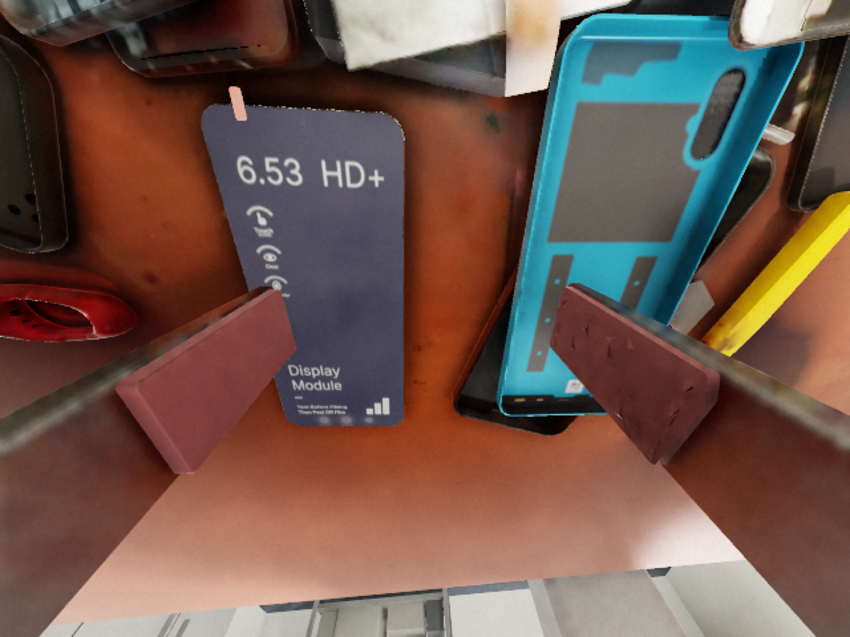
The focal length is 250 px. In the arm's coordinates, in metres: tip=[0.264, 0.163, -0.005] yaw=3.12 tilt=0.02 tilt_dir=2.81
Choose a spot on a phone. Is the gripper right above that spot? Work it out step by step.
Phone: at (275, 170)
Going straight down, the gripper lands at: (419, 273)
Gap right in the image ≈ -0.056 m
Gap up in the image ≈ 0.044 m
Image right, in the arm's axes = (cos(yaw), sin(yaw)) = (cos(3.12), sin(3.12)) = (-1.000, 0.022)
Image up, in the arm's axes = (-sin(yaw), cos(yaw)) = (-0.022, -1.000)
Move = gap right × image right + gap up × image up = -0.056 × (-1.000, 0.022) + 0.044 × (-0.022, -1.000) = (0.055, -0.045) m
Goal = tip + move = (0.264, 0.163) + (0.055, -0.045) = (0.319, 0.118) m
Length of the move = √(0.055² + (-0.045)²) = 0.071 m
Lined up (within 0.02 m)? 0.071 ≥ 0.02, so no
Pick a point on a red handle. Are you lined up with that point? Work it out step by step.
Red handle: at (102, 316)
Going straight down, the gripper lands at: (419, 273)
Gap right in the image ≈ -0.147 m
Gap up in the image ≈ -0.015 m
Image right, in the arm's axes = (cos(yaw), sin(yaw)) = (cos(3.12), sin(3.12)) = (-1.000, 0.022)
Image up, in the arm's axes = (-sin(yaw), cos(yaw)) = (-0.022, -1.000)
Move = gap right × image right + gap up × image up = -0.147 × (-1.000, 0.022) + (-0.015) × (-0.022, -1.000) = (0.147, 0.012) m
Goal = tip + move = (0.264, 0.163) + (0.147, 0.012) = (0.411, 0.175) m
Length of the move = √(0.147² + 0.012²) = 0.147 m
Lined up (within 0.02 m)? 0.147 ≥ 0.02, so no
